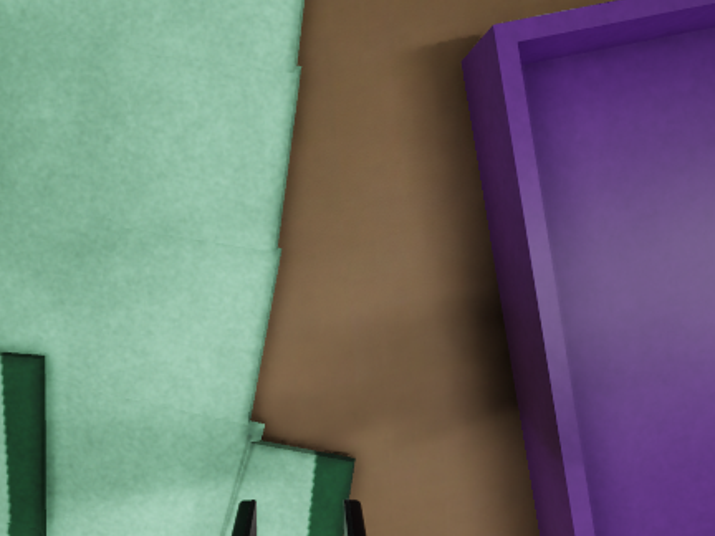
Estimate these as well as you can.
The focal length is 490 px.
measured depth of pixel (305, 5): 22.1 centimetres
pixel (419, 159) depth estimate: 23.1 centimetres
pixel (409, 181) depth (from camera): 23.1 centimetres
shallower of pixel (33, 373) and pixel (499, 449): pixel (33, 373)
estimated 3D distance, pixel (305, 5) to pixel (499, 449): 22.5 centimetres
